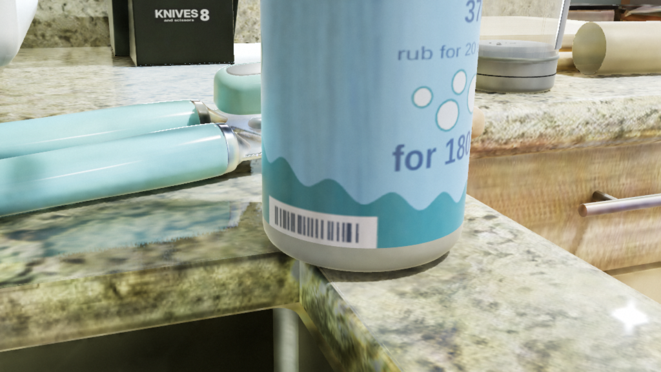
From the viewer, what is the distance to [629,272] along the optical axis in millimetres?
595

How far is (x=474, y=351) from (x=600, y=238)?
0.457m

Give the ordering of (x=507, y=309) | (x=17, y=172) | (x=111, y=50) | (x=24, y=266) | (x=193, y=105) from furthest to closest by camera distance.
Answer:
(x=111, y=50), (x=193, y=105), (x=17, y=172), (x=24, y=266), (x=507, y=309)

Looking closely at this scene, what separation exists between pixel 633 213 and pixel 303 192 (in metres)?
0.471

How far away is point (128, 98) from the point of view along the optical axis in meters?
0.479

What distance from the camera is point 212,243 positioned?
223 mm

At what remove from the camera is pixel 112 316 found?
0.664ft

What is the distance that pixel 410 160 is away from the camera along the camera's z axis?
0.613 feet

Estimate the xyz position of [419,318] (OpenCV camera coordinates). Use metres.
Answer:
(0.023, 0.035, 0.176)

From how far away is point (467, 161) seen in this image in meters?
0.207

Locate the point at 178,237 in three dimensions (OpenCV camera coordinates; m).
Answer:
(-0.052, 0.018, 0.227)

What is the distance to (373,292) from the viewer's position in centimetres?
19.0

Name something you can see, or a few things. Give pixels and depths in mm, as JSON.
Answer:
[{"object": "tan tube", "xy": [594, 44], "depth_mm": 637}]

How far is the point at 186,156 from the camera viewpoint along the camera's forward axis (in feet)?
0.891

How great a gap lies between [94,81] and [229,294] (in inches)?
15.53

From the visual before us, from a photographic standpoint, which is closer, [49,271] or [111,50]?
[49,271]

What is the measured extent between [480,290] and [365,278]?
3.4 centimetres

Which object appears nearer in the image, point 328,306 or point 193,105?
point 328,306
